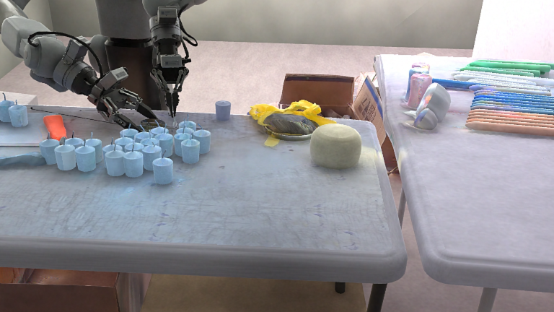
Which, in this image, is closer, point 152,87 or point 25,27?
point 25,27

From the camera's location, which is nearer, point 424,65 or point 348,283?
point 348,283

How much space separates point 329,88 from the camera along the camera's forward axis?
1847 mm

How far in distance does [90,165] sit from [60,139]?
0.528ft

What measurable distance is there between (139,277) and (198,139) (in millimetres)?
634

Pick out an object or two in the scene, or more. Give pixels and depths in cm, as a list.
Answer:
- blue candle (114, 165): 107.2 cm
- grey stone (279, 119): 129.7 cm
- pale green round block (344, 152): 113.2 cm

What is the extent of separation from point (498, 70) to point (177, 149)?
1.101 metres

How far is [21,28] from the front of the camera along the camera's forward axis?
1.358m

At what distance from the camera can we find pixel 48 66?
50.82 inches

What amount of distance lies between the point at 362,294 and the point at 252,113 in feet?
1.680

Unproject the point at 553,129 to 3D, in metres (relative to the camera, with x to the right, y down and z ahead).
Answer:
(0.652, -0.062, 1.317)

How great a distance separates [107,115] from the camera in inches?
50.52

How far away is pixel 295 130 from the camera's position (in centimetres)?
130.4

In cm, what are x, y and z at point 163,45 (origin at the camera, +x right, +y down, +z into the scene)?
(-27.7, -27.0, 136.2)

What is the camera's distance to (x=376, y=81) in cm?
274.5

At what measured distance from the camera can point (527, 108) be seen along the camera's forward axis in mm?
1447

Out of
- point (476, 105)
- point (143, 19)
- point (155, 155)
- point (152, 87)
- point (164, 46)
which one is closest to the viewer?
point (155, 155)

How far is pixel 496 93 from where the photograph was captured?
1.545 metres
